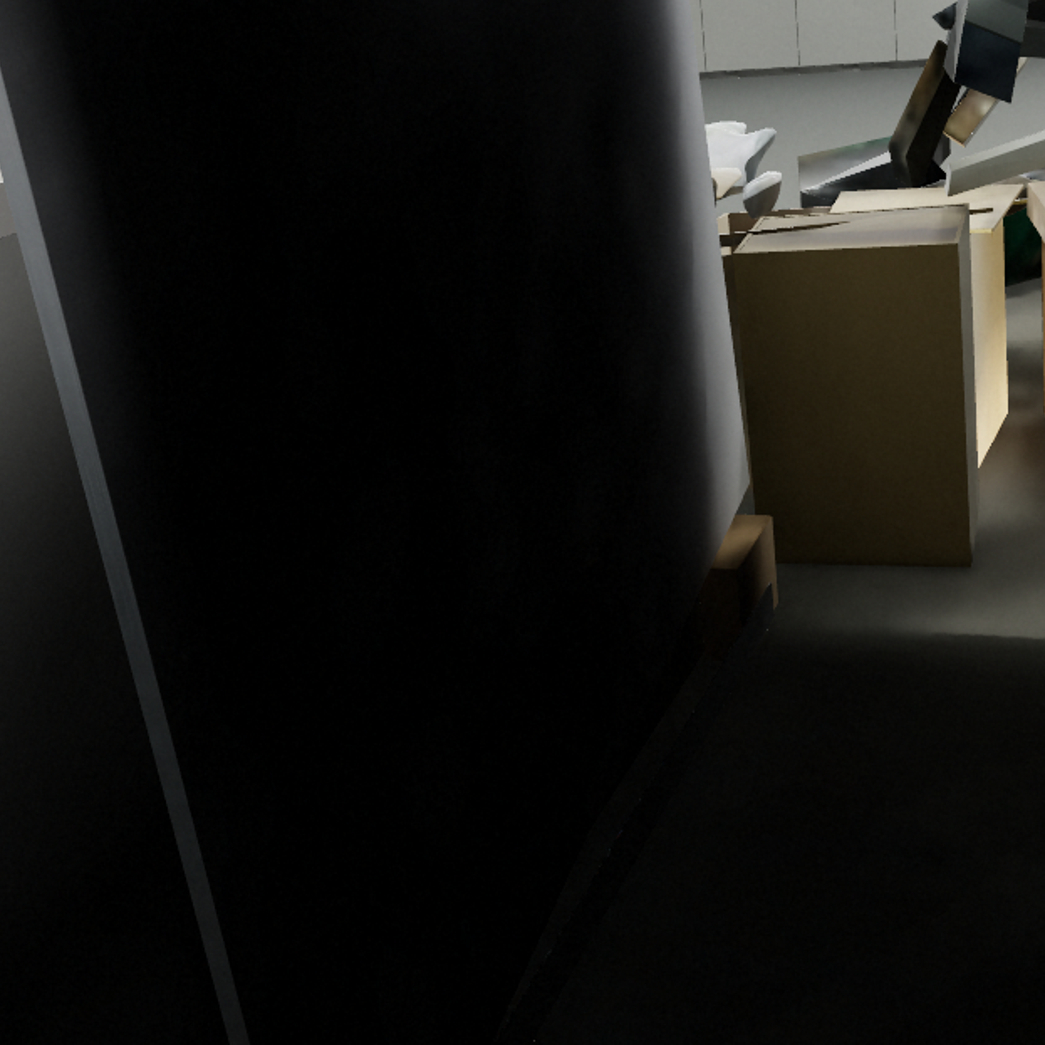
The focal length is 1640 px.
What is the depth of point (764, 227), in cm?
239.1
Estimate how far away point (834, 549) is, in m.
2.34
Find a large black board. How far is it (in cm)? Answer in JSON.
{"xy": [448, 83], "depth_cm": 130.4}
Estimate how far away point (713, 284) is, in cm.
207.4
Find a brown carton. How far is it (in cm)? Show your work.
Position in the image: (893, 478)
Endpoints: (850, 211), (863, 565)
Apparent size = √((863 − 850)² + (565 − 211)²) = 354 px
Real size ≈ 50.5 cm
Distance from the camera = focal length × real size / apparent size = 1640 × 50.5 / 354 = 234.0 cm
